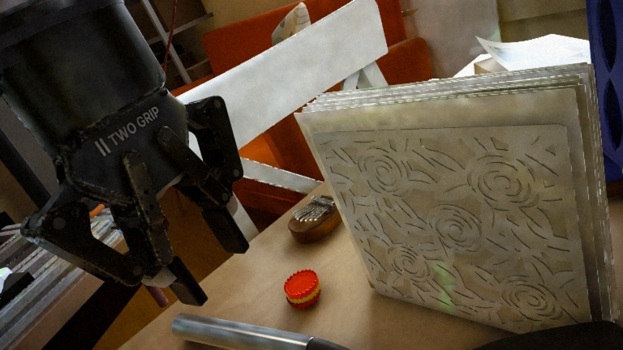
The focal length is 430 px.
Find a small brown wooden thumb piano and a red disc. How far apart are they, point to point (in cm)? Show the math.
Small brown wooden thumb piano: at (314, 227), depth ~ 44.6 cm
Red disc: at (304, 279), depth ~ 38.1 cm
Difference in the image plane ~ 3.9 cm
Depth difference = 44.6 - 38.1 = 6.5 cm
Distance = sqrt(difference in the image plane**2 + depth difference**2) = sqrt(3.9**2 + 6.5**2) = 7.6 cm
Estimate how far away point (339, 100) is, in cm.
27.4
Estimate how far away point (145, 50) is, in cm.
22.4
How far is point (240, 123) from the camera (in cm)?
56.8
